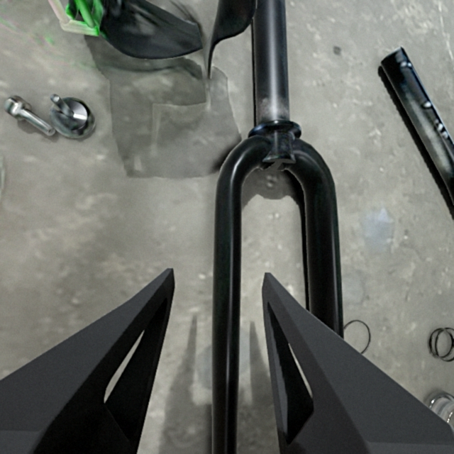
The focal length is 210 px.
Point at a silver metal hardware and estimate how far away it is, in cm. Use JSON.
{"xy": [66, 110], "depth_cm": 15.9}
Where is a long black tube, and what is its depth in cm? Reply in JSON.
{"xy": [415, 99], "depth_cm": 23.0}
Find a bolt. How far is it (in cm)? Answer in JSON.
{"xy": [11, 104], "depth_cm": 15.2}
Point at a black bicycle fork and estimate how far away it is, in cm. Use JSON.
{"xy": [265, 153], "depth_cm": 16.9}
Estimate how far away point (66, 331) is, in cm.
16.7
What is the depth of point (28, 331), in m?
0.162
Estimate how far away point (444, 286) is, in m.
0.251
